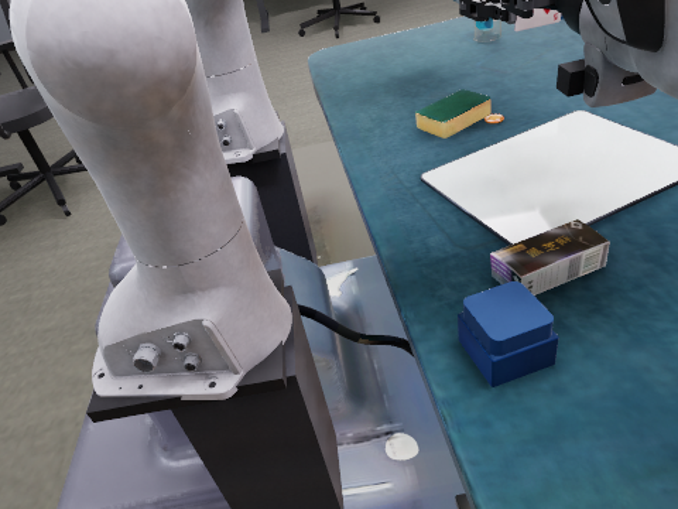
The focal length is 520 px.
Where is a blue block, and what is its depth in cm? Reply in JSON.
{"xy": [500, 320], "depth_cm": 45.6}
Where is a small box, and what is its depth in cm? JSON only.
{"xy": [581, 253], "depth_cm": 53.4}
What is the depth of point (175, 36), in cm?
29.9
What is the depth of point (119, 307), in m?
0.513
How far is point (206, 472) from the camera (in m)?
0.859
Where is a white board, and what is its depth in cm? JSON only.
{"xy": [537, 163], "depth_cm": 73.1}
